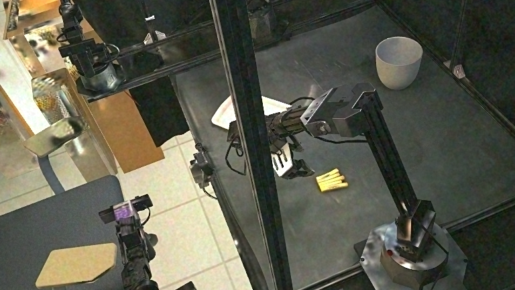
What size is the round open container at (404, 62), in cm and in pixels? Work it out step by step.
Actual size ≈ 14.7 cm
Edge pixels: (399, 37), (399, 89)
Apparent size = 89 - 37 = 52 px
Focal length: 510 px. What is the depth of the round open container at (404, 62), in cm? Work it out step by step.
Depth = focal length * actual size / apparent size = 510 * 14.7 / 52 = 144.2 cm
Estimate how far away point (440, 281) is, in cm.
98.4
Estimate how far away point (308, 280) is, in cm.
110.9
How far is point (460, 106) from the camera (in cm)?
137.6
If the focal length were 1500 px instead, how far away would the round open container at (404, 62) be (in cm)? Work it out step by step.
Depth = focal length * actual size / apparent size = 1500 * 14.7 / 52 = 424.0 cm
